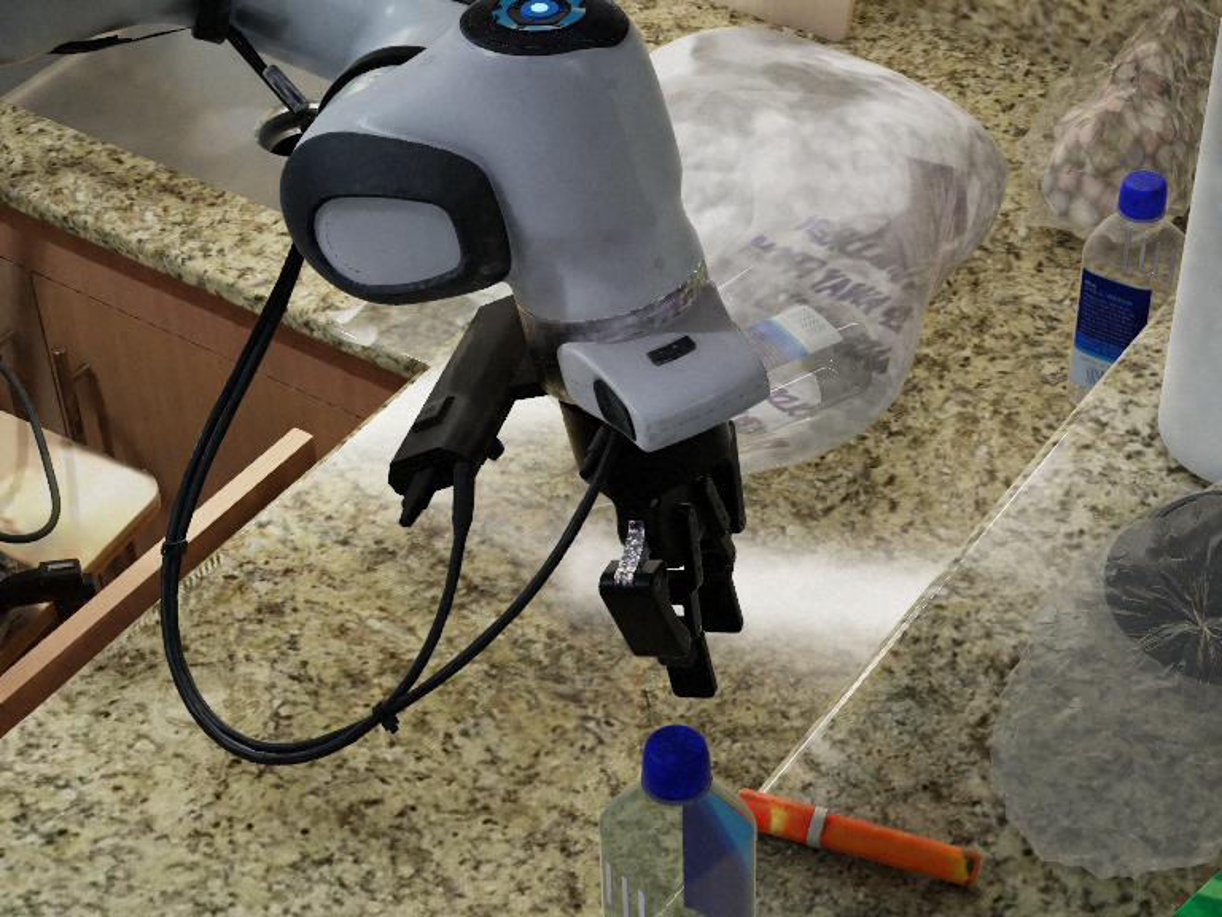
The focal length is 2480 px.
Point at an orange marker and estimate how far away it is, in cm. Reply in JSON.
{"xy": [926, 855], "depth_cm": 125.9}
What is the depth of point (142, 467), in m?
2.144
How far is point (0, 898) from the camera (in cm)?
142.6
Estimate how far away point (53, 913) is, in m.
1.417
